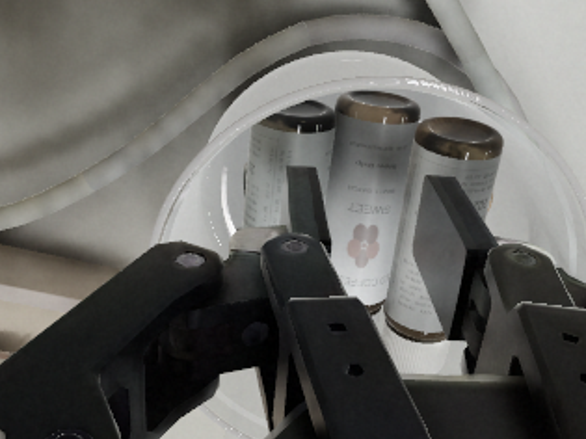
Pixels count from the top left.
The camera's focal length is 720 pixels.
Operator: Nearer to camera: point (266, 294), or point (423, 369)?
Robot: point (266, 294)
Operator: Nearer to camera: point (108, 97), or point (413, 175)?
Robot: point (413, 175)
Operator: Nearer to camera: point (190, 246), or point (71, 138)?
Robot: point (190, 246)
